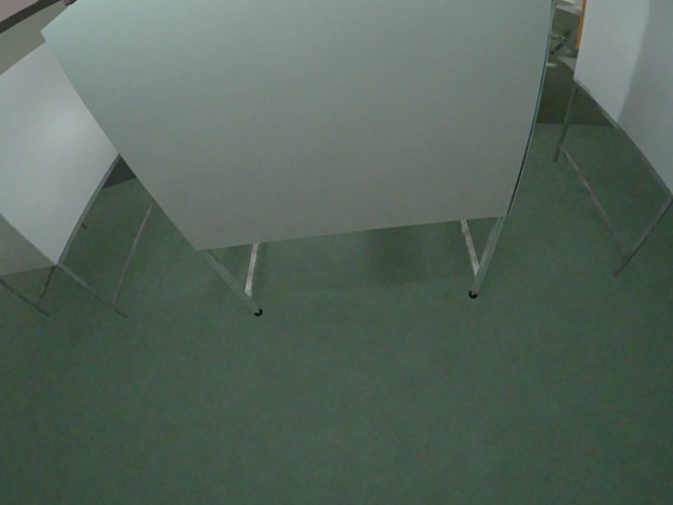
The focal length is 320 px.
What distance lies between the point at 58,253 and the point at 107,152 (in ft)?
2.753

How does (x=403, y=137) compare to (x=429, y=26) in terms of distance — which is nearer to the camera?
(x=429, y=26)

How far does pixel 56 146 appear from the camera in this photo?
4.487ft

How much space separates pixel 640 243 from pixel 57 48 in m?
2.535

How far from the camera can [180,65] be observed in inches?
24.75

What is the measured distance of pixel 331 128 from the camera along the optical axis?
2.669ft

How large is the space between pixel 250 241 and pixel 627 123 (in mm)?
2004

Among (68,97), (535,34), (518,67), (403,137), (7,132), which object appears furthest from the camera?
(68,97)

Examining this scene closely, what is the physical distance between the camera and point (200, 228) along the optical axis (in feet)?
3.811

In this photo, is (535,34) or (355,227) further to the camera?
(355,227)

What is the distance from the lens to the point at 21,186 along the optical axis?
3.724 feet

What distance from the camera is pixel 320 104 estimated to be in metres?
0.751

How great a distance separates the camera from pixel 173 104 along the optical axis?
719 mm

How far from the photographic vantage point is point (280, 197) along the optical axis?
1030 millimetres

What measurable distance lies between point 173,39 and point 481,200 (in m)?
1.039

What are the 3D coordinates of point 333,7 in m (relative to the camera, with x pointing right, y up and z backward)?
(-0.004, 0.512, -0.544)

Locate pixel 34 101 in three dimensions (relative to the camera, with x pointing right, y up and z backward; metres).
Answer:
(-1.754, 0.894, -1.151)

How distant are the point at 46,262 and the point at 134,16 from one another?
1609mm

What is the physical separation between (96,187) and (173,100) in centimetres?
157.4

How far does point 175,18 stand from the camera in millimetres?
527

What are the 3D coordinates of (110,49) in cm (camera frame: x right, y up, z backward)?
(-55.8, 50.9, -55.5)

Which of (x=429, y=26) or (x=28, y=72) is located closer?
(x=429, y=26)

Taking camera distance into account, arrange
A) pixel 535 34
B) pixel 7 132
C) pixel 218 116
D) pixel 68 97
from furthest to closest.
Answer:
pixel 68 97, pixel 7 132, pixel 218 116, pixel 535 34
